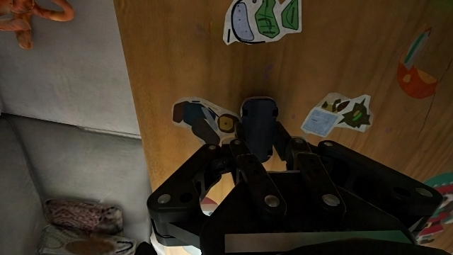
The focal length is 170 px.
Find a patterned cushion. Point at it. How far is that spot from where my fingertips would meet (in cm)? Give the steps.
Where the fingertips would meet: pixel (256, 130), depth: about 16.8 cm
Patterned cushion: pixel (106, 219), depth: about 90.7 cm
Ahead = object depth - fingertip depth = 90.7 - 16.8 = 73.9 cm
Right of the fingertips: about -67.4 cm
Down from the fingertips: about 48.9 cm
Straight-line distance = sqrt(ahead^2 + right^2 + down^2) = sqrt(73.9^2 + (-67.4)^2 + 48.9^2) = 111.3 cm
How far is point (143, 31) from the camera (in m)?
0.137
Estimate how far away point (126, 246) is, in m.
0.926
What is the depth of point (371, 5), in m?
0.133
